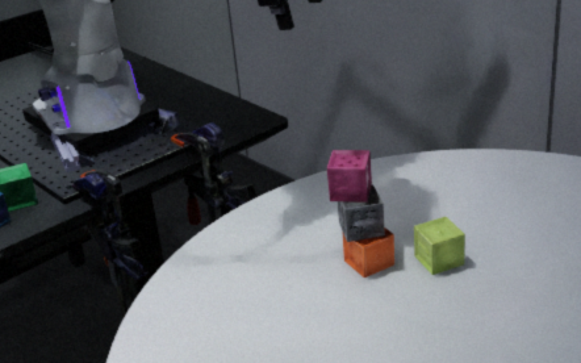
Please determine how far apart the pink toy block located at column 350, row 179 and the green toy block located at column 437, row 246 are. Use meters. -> 0.15
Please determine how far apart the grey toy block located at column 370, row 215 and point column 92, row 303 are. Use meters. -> 1.47
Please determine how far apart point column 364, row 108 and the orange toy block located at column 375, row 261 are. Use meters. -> 1.35
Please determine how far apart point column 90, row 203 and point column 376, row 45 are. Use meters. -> 1.18
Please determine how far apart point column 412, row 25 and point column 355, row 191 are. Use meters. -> 1.17
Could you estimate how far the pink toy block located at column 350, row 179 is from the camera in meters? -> 1.19
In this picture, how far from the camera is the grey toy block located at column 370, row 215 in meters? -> 1.20
